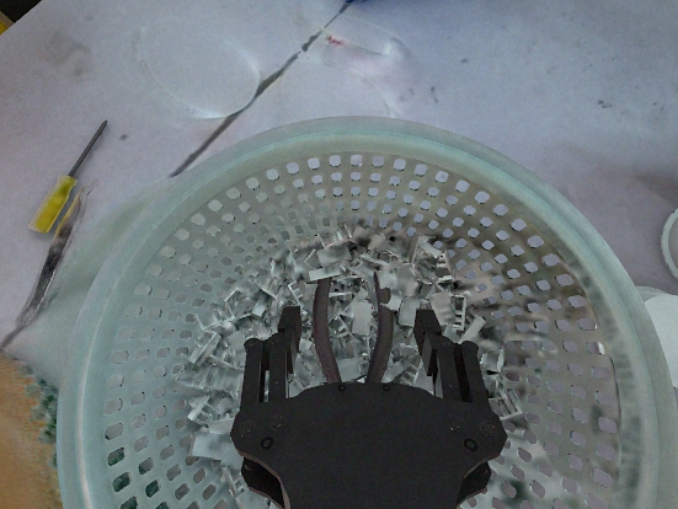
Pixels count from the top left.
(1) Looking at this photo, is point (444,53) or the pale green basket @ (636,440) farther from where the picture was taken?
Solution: point (444,53)
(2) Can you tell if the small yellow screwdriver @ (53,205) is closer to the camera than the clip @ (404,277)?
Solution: no
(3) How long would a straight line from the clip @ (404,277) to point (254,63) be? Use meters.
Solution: around 0.21 m
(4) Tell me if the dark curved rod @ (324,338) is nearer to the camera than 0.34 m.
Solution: yes
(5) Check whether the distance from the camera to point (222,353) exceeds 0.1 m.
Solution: yes
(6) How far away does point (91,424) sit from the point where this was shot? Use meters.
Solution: around 0.14 m
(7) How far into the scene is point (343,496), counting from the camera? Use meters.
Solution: around 0.09 m
